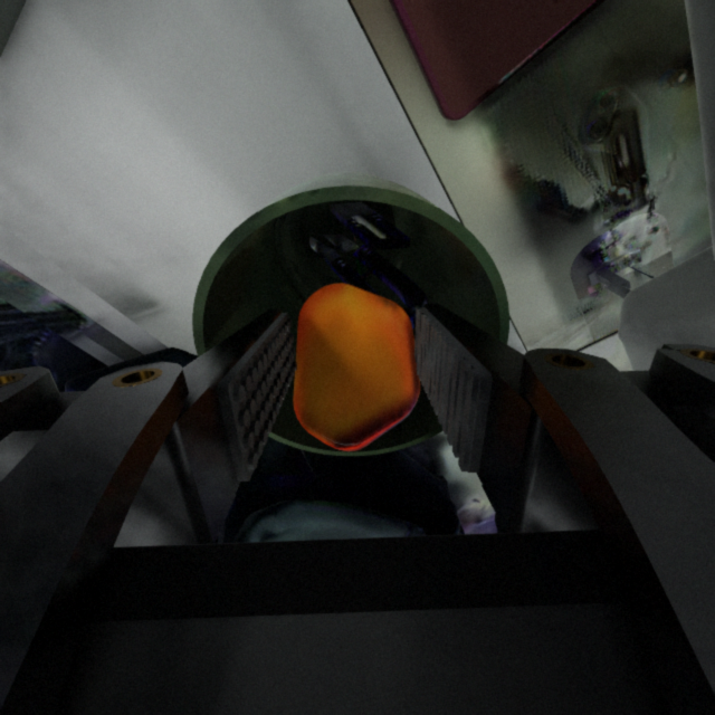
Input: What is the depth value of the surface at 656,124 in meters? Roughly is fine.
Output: 0.20 metres.
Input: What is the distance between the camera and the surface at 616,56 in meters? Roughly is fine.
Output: It's about 0.18 metres away.
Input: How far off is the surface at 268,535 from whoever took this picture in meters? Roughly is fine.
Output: 0.22 metres from the camera.
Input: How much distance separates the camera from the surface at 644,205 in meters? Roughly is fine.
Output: The depth is 0.22 metres.
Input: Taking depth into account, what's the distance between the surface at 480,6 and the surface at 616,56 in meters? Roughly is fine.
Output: The distance is about 0.09 metres.
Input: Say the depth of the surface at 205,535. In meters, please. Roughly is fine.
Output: The camera is 0.05 metres from the surface at 205,535.
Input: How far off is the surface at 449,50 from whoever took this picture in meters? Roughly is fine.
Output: Looks like 0.17 metres.
